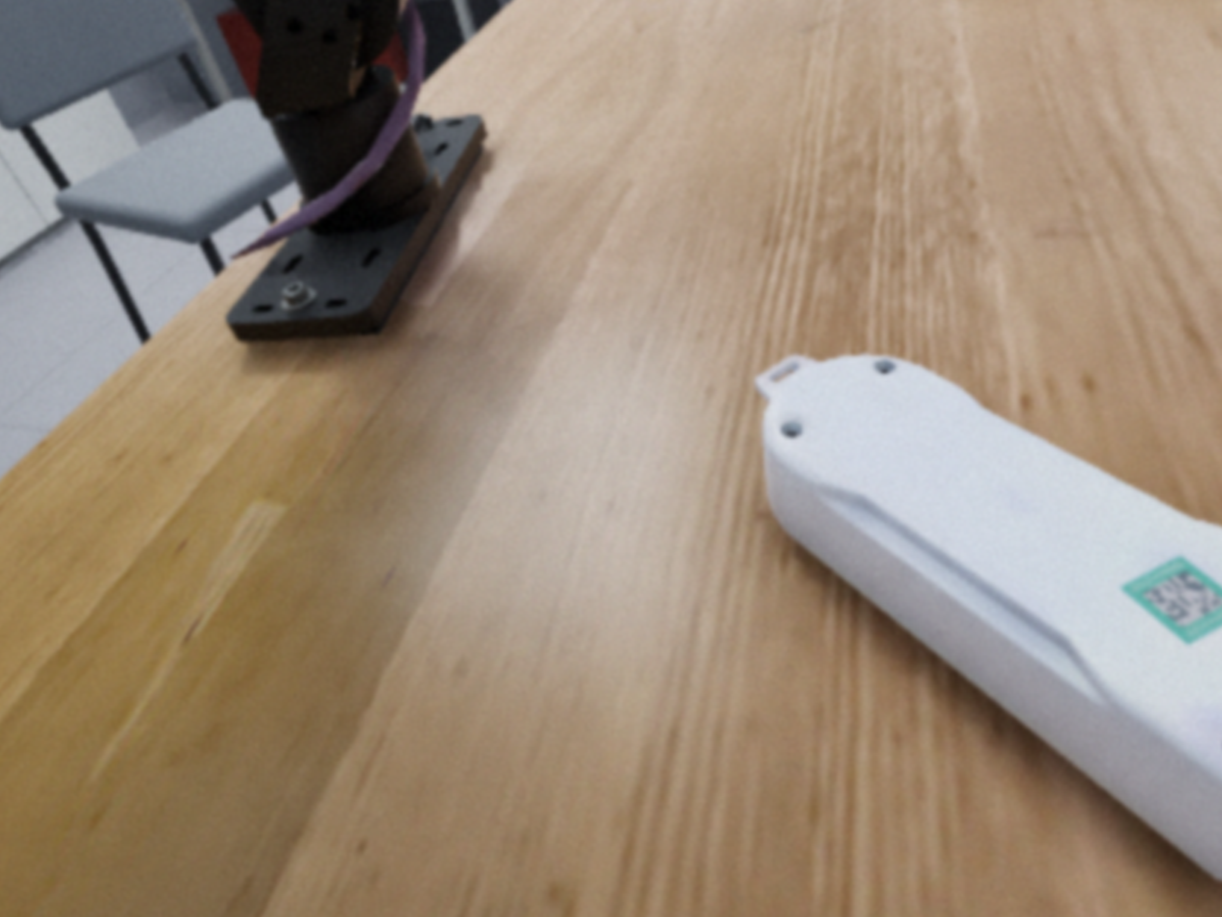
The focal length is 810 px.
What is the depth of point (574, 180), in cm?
42.2
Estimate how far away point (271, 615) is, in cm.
23.6
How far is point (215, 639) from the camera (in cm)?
23.4
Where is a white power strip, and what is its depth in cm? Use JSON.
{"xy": [1173, 627], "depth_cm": 15.0}
